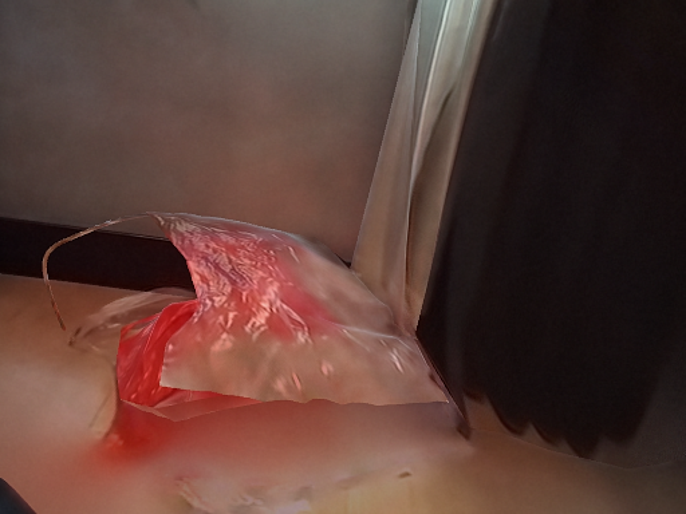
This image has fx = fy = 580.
farther from viewpoint the spot at 362,340 vs the spot at 228,358: the spot at 362,340
closest to lens, the spot at 275,371 or the spot at 255,259: the spot at 275,371
the red plastic bag at pixel 269,285 z distance from camera: 0.646 meters
